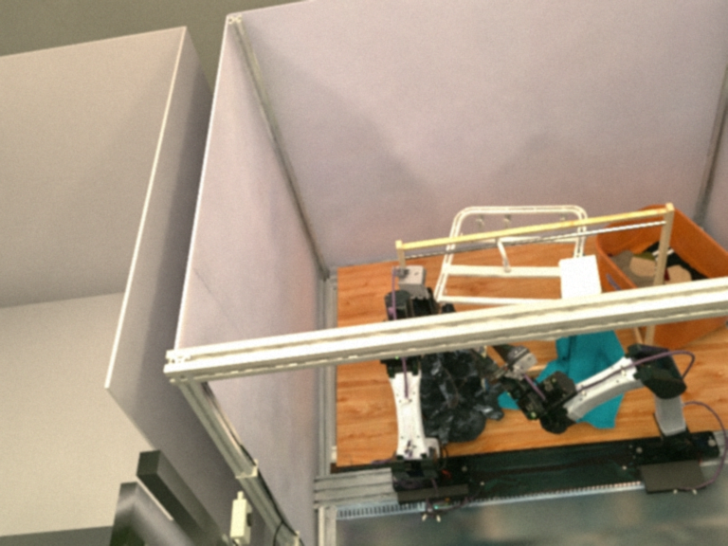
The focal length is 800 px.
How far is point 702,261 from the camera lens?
7.460 ft

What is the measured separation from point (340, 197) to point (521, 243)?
74.5 cm

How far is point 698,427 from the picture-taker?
2.047 metres

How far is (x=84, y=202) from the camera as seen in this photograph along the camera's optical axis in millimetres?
2386

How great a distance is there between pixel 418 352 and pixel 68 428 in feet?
5.211

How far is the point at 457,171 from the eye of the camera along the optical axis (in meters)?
2.332

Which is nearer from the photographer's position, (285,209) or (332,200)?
(285,209)

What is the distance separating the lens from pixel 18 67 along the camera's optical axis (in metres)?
2.023

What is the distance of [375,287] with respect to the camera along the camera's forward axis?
252.0 centimetres

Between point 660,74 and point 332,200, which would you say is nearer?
point 660,74

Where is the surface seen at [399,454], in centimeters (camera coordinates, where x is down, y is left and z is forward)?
(37.4, -7.3, 164.7)

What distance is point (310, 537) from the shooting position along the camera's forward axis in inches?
79.20

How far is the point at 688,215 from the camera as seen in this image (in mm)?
2514

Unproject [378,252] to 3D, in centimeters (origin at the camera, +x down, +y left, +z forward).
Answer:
(-6.6, -4.8, 259.1)

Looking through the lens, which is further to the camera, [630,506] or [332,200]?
[332,200]

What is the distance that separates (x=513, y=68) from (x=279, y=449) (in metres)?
1.122

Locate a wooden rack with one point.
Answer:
[652, 213]

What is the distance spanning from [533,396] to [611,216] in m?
0.432
